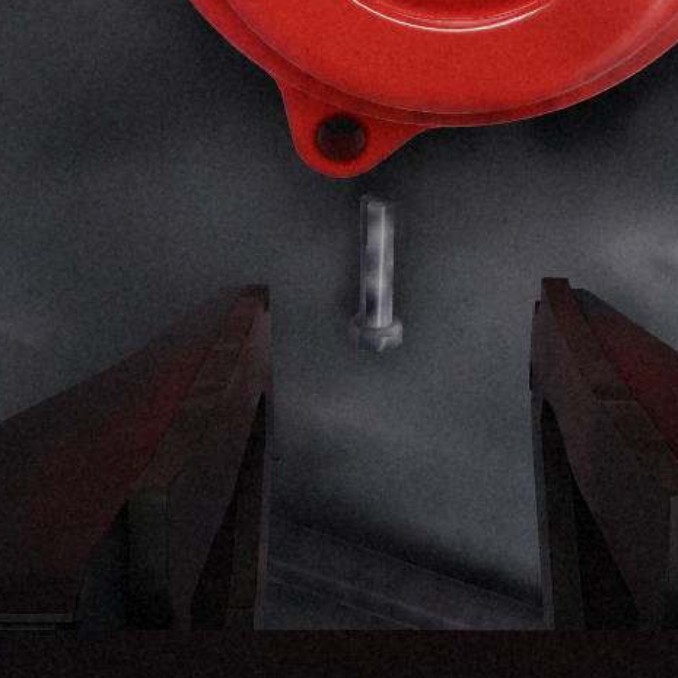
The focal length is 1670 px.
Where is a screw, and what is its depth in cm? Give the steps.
Pixel: (372, 327)
Endpoints: (375, 191), (375, 353)
Size in the image = 353 - 191 = 162 px
Physical size ≈ 1.9 cm
Depth = focal length · physical size / size in the image = 1670 · 1.9 / 162 = 19.6 cm
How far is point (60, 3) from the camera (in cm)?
18.1
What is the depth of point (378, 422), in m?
0.207
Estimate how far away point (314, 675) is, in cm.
8.5
